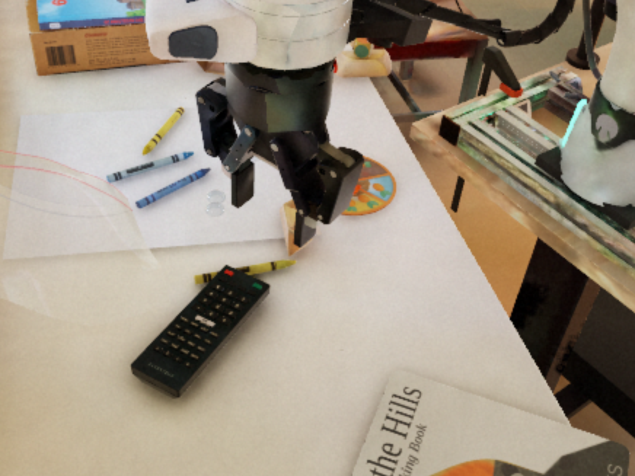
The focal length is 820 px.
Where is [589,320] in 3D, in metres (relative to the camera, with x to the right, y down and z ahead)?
(0.610, 0.187, 1.829)

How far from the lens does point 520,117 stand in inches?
50.12

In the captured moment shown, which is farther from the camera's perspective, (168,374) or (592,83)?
(592,83)

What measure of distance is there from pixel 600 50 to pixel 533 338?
1.908ft

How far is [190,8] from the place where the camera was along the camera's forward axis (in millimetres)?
503

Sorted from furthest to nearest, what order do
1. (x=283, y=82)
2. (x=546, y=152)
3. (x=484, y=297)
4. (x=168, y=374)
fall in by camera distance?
(x=546, y=152), (x=484, y=297), (x=168, y=374), (x=283, y=82)

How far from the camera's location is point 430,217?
78.4cm

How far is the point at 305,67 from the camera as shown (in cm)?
51.5

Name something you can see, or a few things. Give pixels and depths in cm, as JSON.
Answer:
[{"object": "black remote control", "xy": [222, 319], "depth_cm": 64.5}, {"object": "pale blue crayon", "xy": [187, 155], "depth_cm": 81.6}, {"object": "transparent plastic sheet", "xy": [47, 267], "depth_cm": 63.6}]

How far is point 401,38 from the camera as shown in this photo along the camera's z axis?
0.565 m

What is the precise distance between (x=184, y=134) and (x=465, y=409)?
1.385 ft

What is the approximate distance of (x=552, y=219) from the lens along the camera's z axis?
1.157 m

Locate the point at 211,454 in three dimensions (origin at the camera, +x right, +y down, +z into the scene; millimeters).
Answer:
(-75, 154, 578)

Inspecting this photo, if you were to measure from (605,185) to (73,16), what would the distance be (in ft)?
2.311

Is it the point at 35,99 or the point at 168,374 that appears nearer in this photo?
the point at 168,374

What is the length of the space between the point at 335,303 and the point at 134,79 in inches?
15.65

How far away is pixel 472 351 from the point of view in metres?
0.664

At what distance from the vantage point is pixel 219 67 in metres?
0.936
